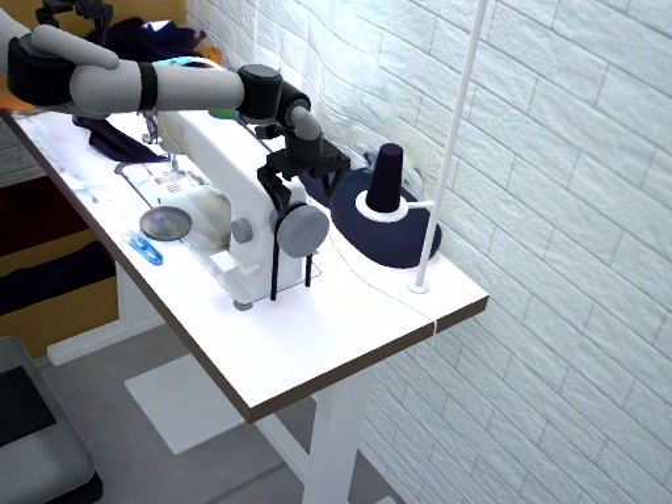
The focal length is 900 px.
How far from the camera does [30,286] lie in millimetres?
2393

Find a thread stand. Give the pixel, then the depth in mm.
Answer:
[424,288], 1645 mm

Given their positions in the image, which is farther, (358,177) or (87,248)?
(87,248)

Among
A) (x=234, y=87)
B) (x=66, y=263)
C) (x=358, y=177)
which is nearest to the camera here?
(x=234, y=87)

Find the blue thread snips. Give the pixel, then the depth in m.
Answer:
(146, 256), 1.625 m

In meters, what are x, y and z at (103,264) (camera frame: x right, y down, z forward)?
(-0.651, 0.035, 2.513)

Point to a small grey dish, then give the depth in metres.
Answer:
(162, 225), 1.708 metres

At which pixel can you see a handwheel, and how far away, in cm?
[297, 242], 146.2 cm

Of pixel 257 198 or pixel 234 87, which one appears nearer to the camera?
pixel 234 87

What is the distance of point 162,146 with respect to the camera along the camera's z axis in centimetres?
174.5

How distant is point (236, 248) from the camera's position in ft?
5.21

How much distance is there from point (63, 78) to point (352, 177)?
70.5 centimetres

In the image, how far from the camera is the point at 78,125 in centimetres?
193.8

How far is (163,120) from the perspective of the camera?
1670 millimetres

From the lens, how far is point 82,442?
1.99 meters

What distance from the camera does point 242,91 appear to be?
1.22 m

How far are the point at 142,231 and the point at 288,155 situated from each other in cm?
44.7

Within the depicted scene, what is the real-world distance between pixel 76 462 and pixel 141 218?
604mm

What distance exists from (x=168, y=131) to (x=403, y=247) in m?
0.48

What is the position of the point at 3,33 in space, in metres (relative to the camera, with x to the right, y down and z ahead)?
(-0.420, -0.276, 1.136)

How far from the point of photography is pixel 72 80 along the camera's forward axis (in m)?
1.13
